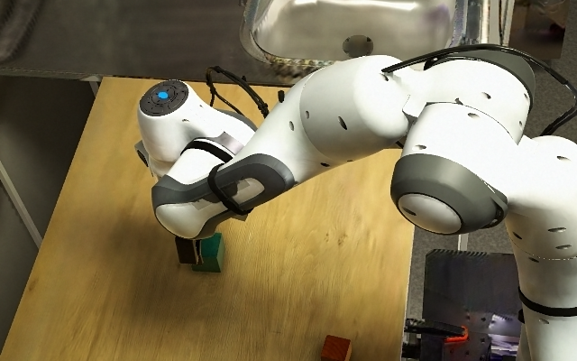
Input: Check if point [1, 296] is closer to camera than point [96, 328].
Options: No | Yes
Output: No
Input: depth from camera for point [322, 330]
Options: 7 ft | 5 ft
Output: 5 ft
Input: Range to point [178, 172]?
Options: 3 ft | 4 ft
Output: 4 ft
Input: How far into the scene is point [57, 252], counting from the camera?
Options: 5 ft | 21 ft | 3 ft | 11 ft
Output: 5 ft
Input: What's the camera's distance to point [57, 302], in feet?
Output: 5 ft
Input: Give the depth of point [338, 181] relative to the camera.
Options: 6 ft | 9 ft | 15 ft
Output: 6 ft
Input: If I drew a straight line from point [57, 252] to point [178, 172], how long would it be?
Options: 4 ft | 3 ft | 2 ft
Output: 2 ft
